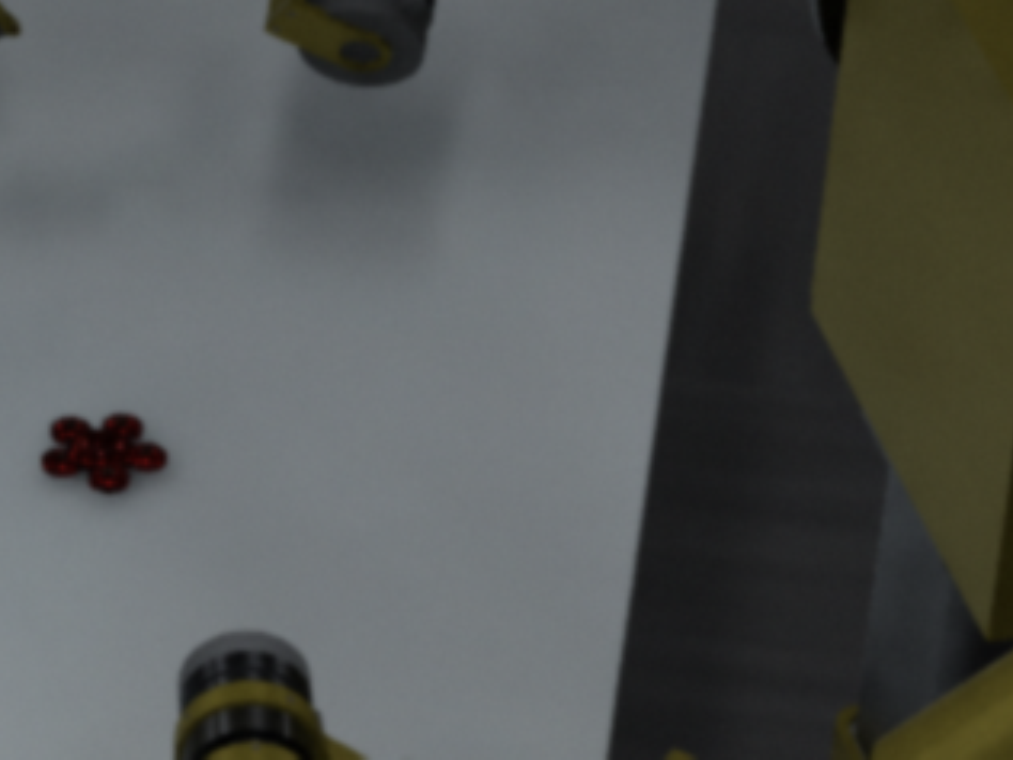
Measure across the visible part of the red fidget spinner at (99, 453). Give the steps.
Physical size ≈ 7.1 cm
Opposite edges: (44, 453), (165, 453)
Size in pixels = 165 − 44 = 121 px
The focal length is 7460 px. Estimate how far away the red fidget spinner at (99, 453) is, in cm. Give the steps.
Depth = focal length × physical size / size in pixels = 7460 × 7.1 / 121 = 437.7 cm
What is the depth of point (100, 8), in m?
4.781
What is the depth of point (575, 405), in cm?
445.6
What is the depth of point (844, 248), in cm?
397.4
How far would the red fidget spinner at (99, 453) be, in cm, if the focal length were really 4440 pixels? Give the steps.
Depth = focal length × physical size / size in pixels = 4440 × 7.1 / 121 = 260.5 cm
